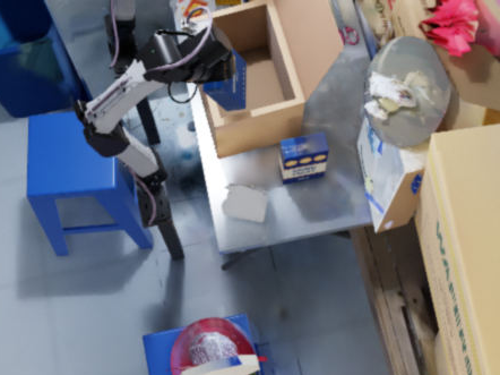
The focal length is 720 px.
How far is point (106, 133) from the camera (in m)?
1.506
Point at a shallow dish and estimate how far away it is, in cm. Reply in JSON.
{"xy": [196, 327], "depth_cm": 192.6}
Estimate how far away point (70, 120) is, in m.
2.193
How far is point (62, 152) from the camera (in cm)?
215.8
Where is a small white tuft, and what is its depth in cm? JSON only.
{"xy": [372, 109], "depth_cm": 152.2}
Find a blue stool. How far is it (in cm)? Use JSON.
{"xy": [61, 151], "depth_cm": 216.0}
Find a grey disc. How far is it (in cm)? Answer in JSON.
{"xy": [430, 113], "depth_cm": 152.5}
